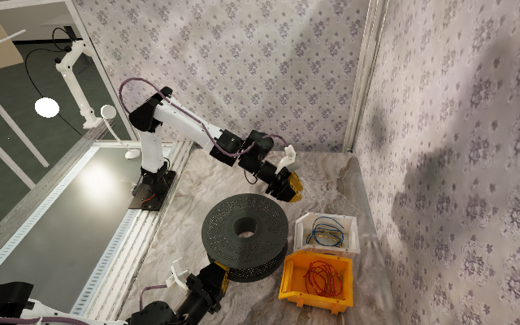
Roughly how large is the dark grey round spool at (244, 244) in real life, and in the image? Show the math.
Real size ≈ 20.7 cm
Opposite edges: (244, 193), (244, 282)
Size in the image = 282 - 193 = 89 px
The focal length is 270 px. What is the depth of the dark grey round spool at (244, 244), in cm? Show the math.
Distance from the camera = focal length · real size / size in the image = 270 · 20.7 / 89 = 62.8 cm
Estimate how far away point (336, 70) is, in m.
0.969
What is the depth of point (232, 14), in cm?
87.8
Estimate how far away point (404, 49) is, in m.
0.676
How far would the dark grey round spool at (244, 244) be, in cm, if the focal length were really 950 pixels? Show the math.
Distance from the camera = focal length · real size / size in the image = 950 · 20.7 / 89 = 221.0 cm
